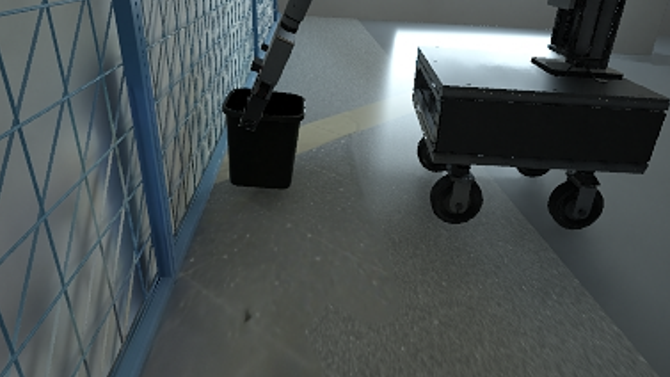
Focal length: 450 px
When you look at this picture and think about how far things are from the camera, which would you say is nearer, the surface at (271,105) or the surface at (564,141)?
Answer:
The surface at (564,141).
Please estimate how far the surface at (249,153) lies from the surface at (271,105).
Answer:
21.1 cm.
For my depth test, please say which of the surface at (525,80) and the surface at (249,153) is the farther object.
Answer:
The surface at (249,153).
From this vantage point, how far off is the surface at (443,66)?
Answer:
111.3 cm.
